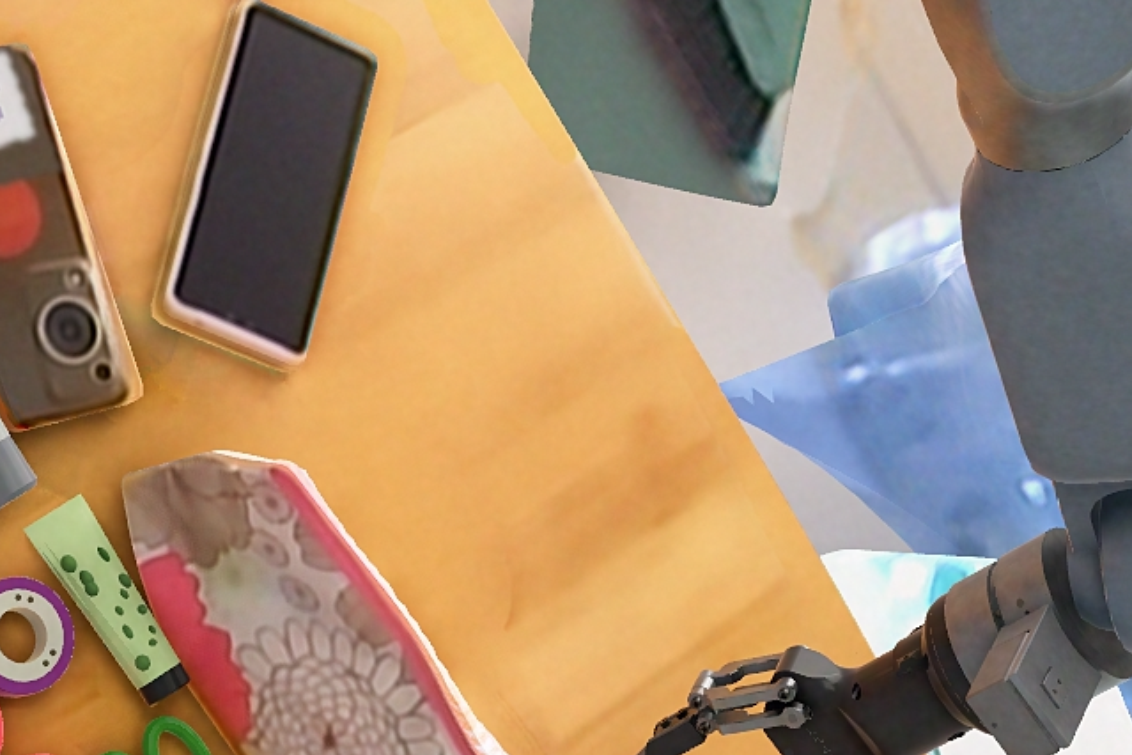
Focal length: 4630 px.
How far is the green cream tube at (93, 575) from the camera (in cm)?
209.2
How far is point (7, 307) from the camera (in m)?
2.07
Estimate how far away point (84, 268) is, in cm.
209.3
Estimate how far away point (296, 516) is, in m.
2.01
